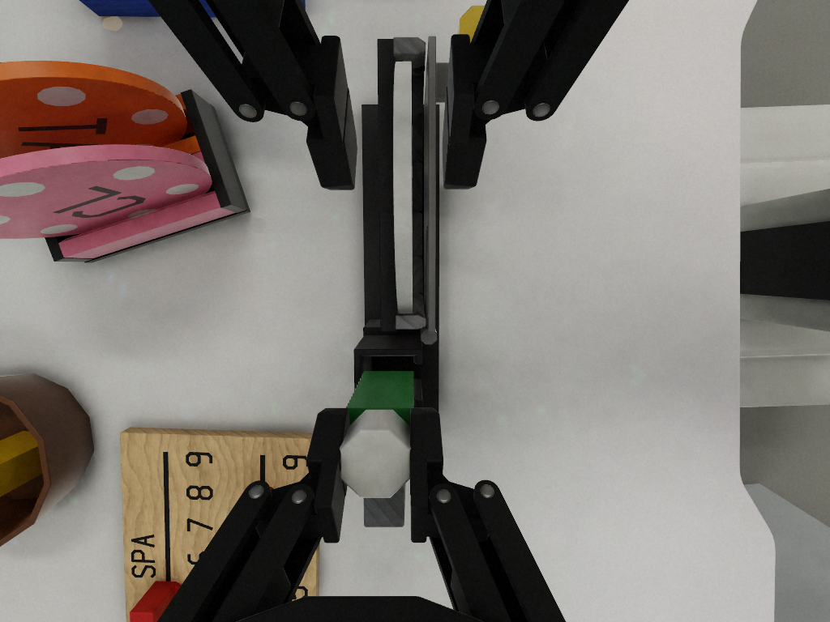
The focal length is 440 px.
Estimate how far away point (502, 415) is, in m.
0.273
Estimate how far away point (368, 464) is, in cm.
11.5
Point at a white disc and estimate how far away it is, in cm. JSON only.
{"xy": [404, 68], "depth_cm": 15.8}
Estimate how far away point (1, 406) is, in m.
0.266
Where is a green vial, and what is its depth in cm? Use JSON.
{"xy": [378, 436], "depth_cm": 11.4}
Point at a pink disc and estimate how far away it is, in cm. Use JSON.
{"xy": [117, 177], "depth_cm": 18.1}
